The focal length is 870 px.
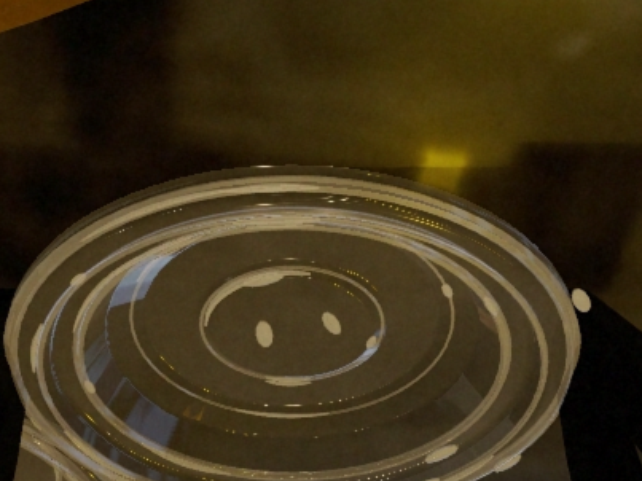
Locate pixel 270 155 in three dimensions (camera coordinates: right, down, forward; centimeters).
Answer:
(-0.7, -1.2, 12.5)

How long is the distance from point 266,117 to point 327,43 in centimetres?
1.4

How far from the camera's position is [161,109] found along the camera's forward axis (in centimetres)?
11.9

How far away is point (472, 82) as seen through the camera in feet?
0.38

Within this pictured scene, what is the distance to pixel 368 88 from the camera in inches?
4.60

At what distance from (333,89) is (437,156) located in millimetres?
19

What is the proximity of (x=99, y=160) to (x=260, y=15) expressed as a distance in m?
0.03

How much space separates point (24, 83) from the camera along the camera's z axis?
0.12 m

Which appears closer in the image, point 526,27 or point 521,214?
point 526,27

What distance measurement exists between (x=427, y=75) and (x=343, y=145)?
16mm

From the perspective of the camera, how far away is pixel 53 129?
121 mm

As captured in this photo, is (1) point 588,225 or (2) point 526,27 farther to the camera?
(1) point 588,225

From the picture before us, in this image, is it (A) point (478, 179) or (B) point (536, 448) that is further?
(B) point (536, 448)

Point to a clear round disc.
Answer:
(183, 284)

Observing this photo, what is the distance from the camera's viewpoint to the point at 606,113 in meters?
0.12

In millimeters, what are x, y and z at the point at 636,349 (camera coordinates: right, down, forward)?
(40, 14, 111)

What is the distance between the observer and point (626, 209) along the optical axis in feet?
0.44

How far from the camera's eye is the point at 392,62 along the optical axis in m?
0.11
